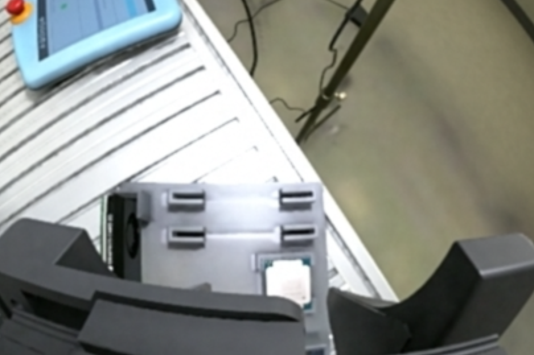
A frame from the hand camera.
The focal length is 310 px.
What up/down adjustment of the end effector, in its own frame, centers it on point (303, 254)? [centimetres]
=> down 8.7
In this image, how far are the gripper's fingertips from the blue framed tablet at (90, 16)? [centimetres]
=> 35.7
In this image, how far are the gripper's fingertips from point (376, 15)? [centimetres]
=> 32.0
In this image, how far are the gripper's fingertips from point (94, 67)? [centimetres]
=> 35.7
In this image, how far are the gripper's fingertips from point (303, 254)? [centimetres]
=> 15.4
